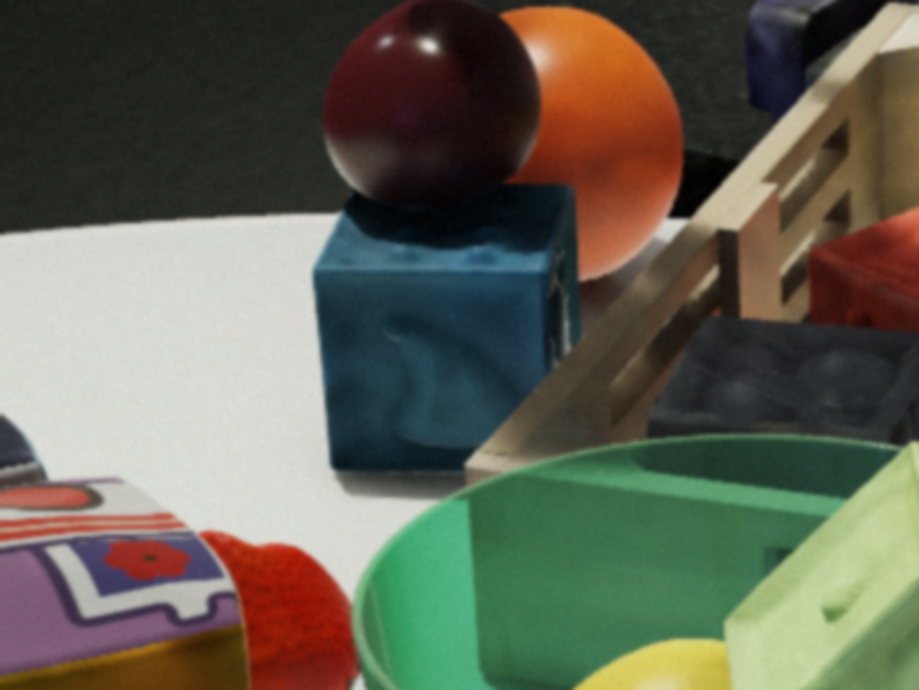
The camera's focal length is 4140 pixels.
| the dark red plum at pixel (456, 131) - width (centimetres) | 5 |
